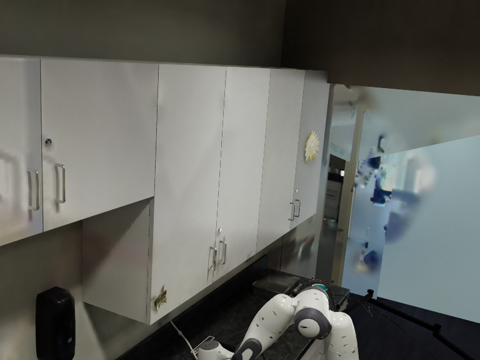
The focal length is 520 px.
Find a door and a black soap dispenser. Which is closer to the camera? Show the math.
Door: at (244, 113), depth ≈ 223.5 cm
Black soap dispenser: at (55, 307), depth ≈ 174.6 cm
Compare the depths: 174.6 < 223.5
Closer: black soap dispenser
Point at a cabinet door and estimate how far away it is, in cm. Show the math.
Position in the image: (184, 89)
Opposite edges: (179, 304), (191, 65)
Size in the image = √((191 − 179)² + (304 − 65)²) = 239 px
Physical size ≈ 90.8 cm
Distance from the camera = focal length × physical size ÷ size in the image = 520 × 90.8 ÷ 239 = 197.6 cm
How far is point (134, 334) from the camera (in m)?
2.339
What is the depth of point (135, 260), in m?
1.832
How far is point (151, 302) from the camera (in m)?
1.837
